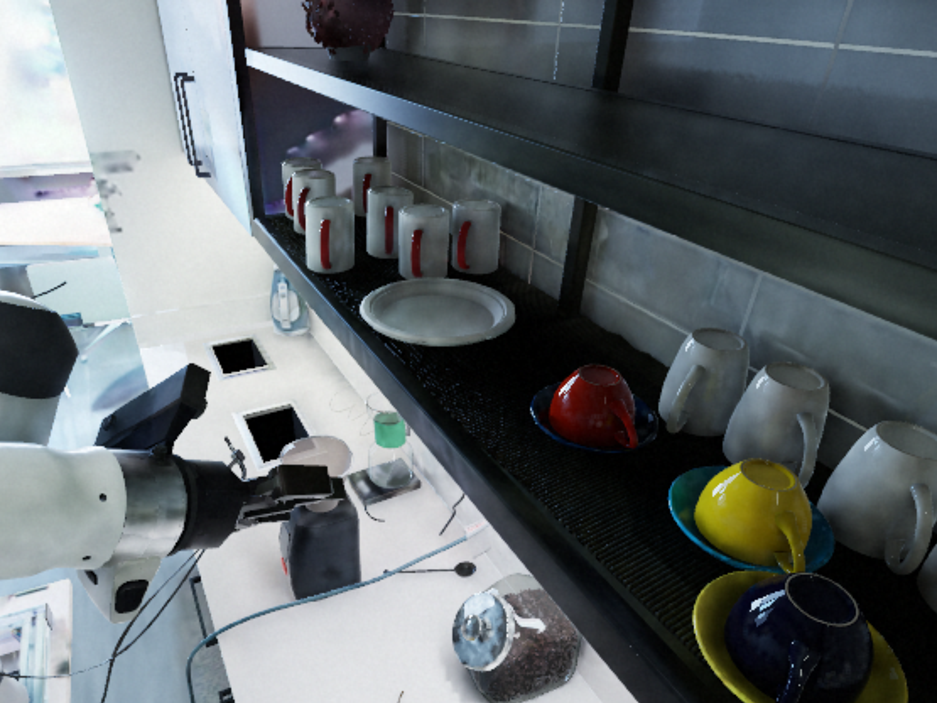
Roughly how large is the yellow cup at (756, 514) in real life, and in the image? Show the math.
Real size ~ 9.0 cm
Edges: (744, 560), (770, 461)
Apparent size = sqrt((770 - 744)**2 + (560 - 461)**2) = 102 px
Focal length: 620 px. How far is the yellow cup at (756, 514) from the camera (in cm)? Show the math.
Distance = focal length * real size / apparent size = 620 * 9.0 / 102 = 54.7 cm
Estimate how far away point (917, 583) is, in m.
0.52
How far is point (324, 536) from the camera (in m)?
1.19
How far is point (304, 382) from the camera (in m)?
2.03
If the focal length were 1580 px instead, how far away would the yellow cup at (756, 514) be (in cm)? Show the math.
Distance = focal length * real size / apparent size = 1580 * 9.0 / 102 = 139.4 cm
